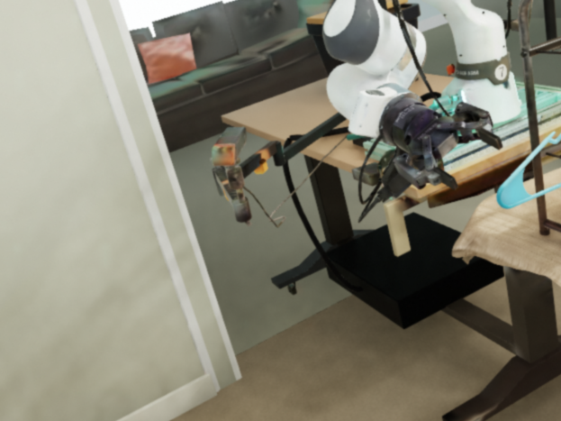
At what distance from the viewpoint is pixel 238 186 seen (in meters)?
1.154

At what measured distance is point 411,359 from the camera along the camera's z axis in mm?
2202

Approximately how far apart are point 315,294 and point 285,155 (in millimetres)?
1214

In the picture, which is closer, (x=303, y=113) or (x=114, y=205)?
(x=114, y=205)

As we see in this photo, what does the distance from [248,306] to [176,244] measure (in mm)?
739

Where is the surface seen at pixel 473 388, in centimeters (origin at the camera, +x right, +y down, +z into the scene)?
(55.7, 51.6, 199.7)

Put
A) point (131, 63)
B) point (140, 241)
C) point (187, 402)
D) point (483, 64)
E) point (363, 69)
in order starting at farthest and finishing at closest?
1. point (187, 402)
2. point (140, 241)
3. point (131, 63)
4. point (483, 64)
5. point (363, 69)

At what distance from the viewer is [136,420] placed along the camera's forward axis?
2181 millimetres

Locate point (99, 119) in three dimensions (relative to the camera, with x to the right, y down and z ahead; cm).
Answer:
(-49.1, -24.7, 194.5)

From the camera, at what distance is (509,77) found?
1.588 metres

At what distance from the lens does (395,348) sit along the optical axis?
2277mm

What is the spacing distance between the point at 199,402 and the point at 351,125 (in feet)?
4.843

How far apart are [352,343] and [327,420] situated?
38.0cm

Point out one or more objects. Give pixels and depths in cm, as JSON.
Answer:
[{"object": "blue clothes hanger", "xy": [507, 197], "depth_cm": 89.8}]

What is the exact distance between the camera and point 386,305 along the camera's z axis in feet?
7.062

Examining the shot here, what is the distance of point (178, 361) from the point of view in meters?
2.224

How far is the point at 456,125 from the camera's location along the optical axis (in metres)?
0.995

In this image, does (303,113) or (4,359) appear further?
(303,113)
